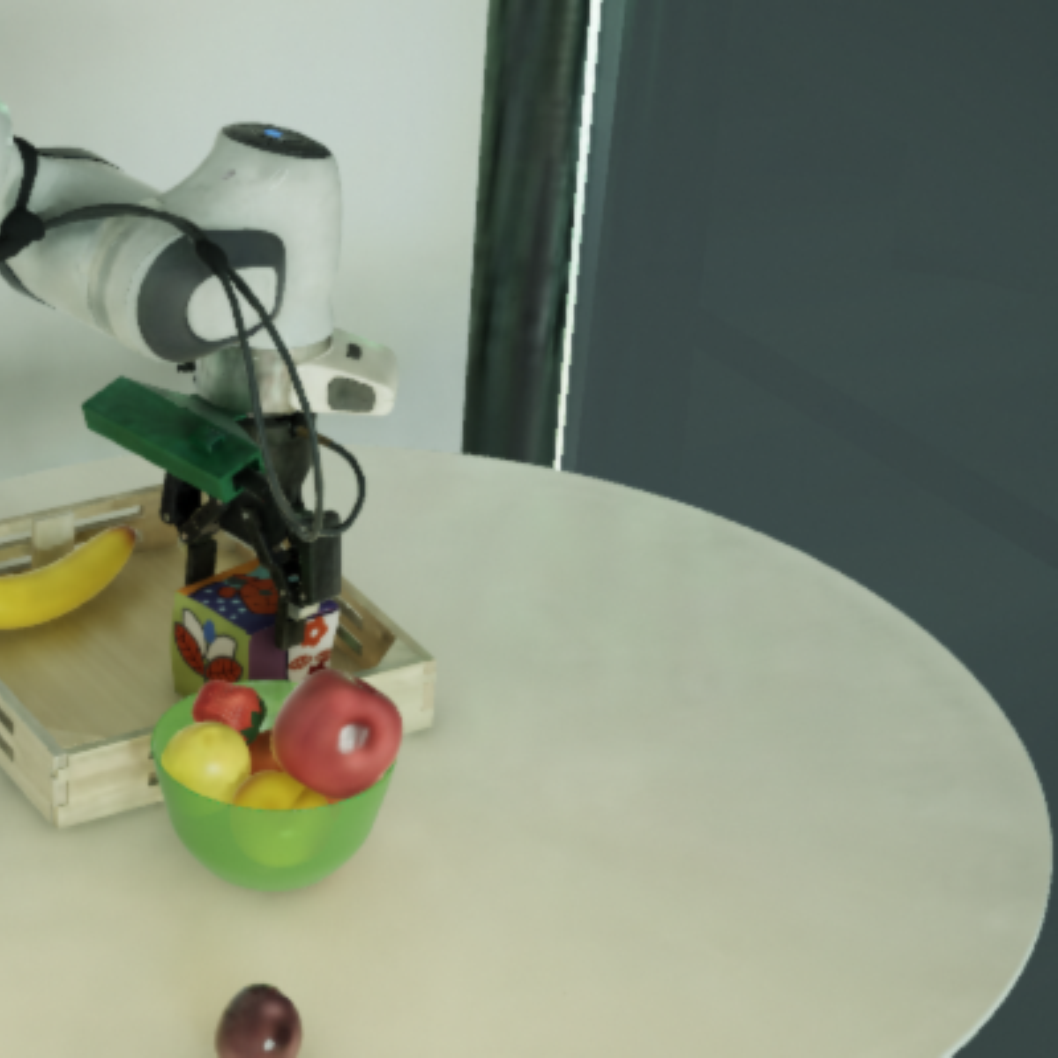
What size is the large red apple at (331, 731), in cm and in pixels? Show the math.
True size ~ 7.8 cm
Opposite edges: (280, 706), (394, 763)
Size in pixels = sqrt((394 - 280)**2 + (763 - 706)**2) = 127 px
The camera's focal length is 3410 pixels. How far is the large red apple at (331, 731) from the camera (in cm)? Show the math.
Depth = focal length * true size / size in pixels = 3410 * 7.8 / 127 = 209.4 cm
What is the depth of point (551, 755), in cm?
228.9
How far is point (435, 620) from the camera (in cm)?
243.9
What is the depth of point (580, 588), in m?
2.492
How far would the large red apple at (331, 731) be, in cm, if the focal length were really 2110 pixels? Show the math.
Depth = focal length * true size / size in pixels = 2110 * 7.8 / 127 = 129.6 cm
